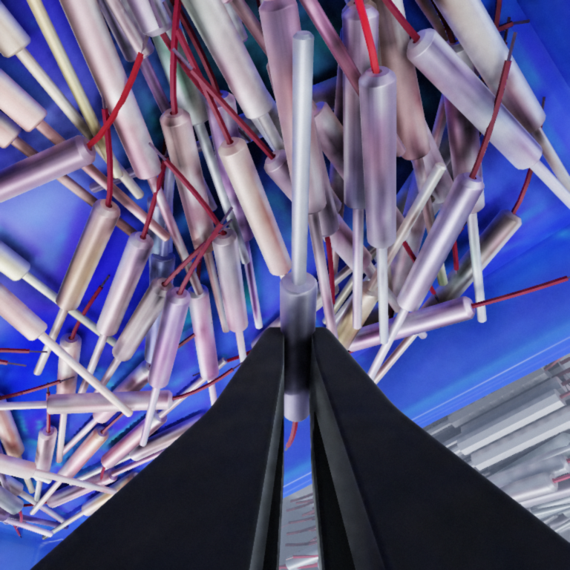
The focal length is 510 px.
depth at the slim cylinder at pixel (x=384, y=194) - 0.094 m
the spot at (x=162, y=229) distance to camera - 0.120 m
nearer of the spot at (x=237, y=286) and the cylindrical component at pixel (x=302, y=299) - the cylindrical component at pixel (x=302, y=299)
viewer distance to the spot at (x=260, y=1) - 0.081 m
